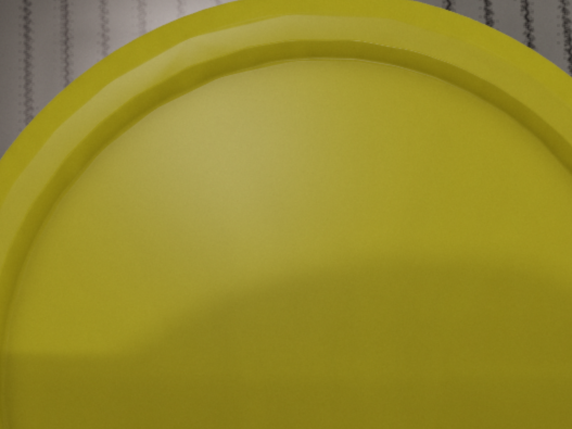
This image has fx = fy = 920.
What's the distance to the point at x=279, y=183 from the camera position (cm)? Roughly is fine.
8
Is the point at x=557, y=144 less than 20 centimeters out from the lens? (Y/N)
Y
Please report the distance between the lens and the point at x=207, y=160. Use cm. Roughly is fine.
8
Work out how far the point at x=471, y=207 is from the camera's viewpoint. Use cm. Roughly is fine.
8
